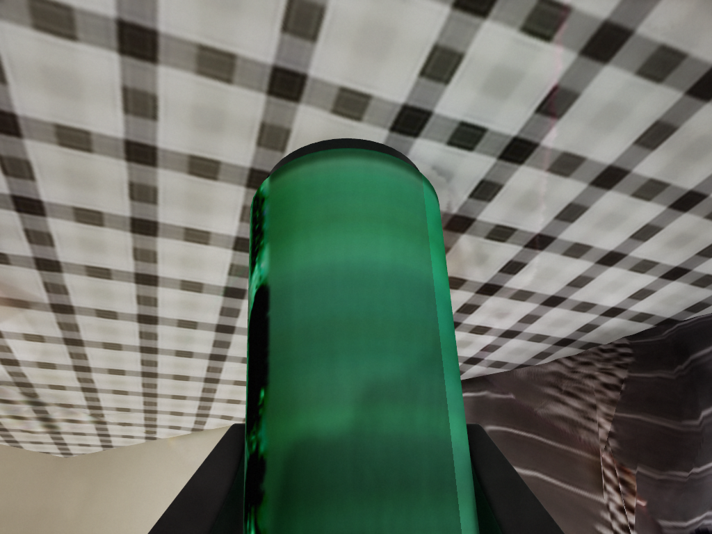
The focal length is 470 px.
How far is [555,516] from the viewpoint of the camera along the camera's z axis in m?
0.255

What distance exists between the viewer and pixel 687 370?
0.799 ft

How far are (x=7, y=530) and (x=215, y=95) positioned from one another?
0.601m

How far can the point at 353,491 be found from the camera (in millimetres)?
70

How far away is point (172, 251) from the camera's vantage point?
0.208 metres

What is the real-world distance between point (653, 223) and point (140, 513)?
0.478 m

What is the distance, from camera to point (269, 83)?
140 mm

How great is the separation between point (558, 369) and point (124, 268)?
270 millimetres

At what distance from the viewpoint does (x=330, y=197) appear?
99mm

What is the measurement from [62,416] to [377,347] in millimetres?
411

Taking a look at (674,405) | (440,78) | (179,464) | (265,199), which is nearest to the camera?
(265,199)

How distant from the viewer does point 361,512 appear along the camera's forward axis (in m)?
0.069

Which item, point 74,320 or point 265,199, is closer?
point 265,199

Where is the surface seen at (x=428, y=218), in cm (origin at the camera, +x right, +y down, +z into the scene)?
(1.6, -1.1, 10.7)

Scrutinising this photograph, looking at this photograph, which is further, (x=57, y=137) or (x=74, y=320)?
(x=74, y=320)

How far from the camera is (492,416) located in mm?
325

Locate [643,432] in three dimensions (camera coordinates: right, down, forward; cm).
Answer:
(15.2, 8.7, 24.8)

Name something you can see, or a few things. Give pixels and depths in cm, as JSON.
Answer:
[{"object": "green cylinder", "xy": [370, 434], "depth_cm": 7.5}]
